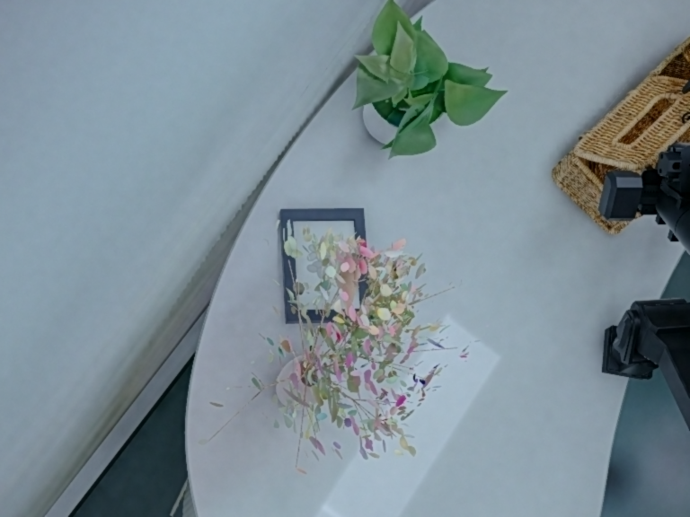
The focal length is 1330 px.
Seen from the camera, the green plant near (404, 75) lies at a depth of 1.72 m.
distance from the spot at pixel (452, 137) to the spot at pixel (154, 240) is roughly 0.68 m
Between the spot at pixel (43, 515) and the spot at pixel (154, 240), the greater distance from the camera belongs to the spot at pixel (43, 515).
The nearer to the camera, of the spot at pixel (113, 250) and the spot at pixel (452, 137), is the spot at pixel (113, 250).
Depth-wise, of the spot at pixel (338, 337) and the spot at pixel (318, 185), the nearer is the spot at pixel (338, 337).
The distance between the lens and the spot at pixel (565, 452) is 1.77 m.
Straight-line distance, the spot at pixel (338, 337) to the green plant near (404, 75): 0.42 m.
